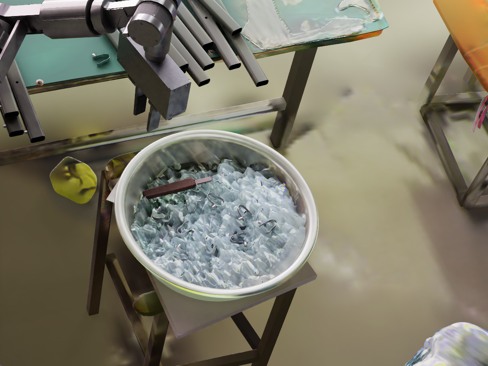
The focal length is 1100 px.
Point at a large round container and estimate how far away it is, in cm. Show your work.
Pixel: (151, 164)
Endpoints: (121, 236), (311, 190)
Size in pixels = √((311 − 121)² + (236 − 190)²) = 195 px
Actual size ≈ 38.4 cm
Depth = focal length × actual size / size in pixels = 1100 × 38.4 / 195 = 216.6 cm
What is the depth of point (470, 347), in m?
1.838
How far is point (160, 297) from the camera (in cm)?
205.6
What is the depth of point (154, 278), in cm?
207.8
